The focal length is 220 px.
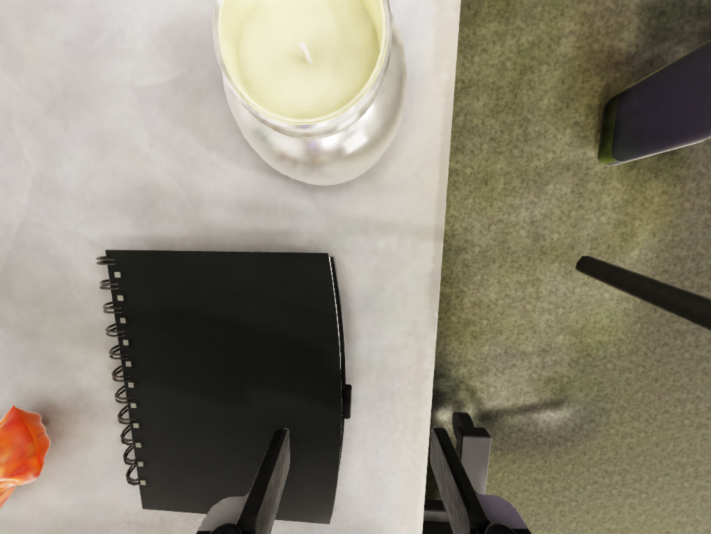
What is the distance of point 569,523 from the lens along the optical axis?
0.672 meters

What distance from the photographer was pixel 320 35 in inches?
3.60

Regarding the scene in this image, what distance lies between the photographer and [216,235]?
5.85 inches

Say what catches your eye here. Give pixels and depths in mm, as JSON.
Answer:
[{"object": "black spiral notebook", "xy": [194, 437], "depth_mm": 142}]

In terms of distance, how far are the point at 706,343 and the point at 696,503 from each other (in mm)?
495

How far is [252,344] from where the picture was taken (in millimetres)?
132

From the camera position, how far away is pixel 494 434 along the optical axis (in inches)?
25.34

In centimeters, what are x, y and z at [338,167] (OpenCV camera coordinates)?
(-0.8, -4.7, 10.5)

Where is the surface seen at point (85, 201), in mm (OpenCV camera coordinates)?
(-180, -43, 149)

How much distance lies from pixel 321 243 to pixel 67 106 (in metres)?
0.183

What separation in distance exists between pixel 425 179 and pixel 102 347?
255 millimetres

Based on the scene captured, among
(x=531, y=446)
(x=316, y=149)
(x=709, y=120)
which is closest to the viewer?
(x=316, y=149)

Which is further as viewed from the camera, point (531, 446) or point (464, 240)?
point (531, 446)

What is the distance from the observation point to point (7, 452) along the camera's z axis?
5.69 inches

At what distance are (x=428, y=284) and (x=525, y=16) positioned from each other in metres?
0.776

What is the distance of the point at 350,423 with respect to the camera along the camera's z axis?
0.162 meters

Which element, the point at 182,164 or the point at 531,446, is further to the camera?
the point at 531,446

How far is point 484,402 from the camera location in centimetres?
63.3
